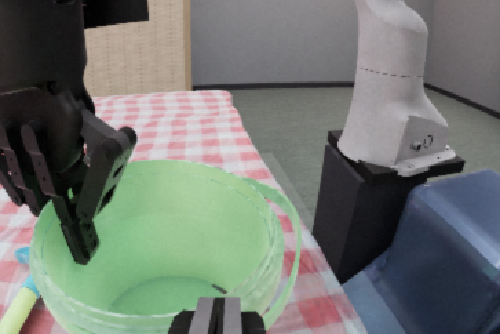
What distance along the pointing axis separates the jaws from the point at 430,239?
a. 22.9cm b. 10.7cm c. 5.0cm
a
Compared with the jaws, is the point at 124,200 on the left or the right?
a. right b. left
b
how much to move the arm left or right and up or down so it lines up with the point at 481,327
a. left: 27.7cm / up: 15.1cm b. right: 27.7cm / up: 15.1cm c. right: 27.7cm / down: 15.1cm d. left: 27.7cm / down: 15.1cm
c
How big a vertical shift, in the gripper's own frame, aims the gripper at the point at 124,200?
up: 1.7cm
Tell me how much farther the gripper must advance to line up with the point at 481,327.
a. 7.5cm b. 25.3cm c. 13.8cm
c
In order to align with the point at 430,239, should the arm translate left or right?
a. left b. right
b
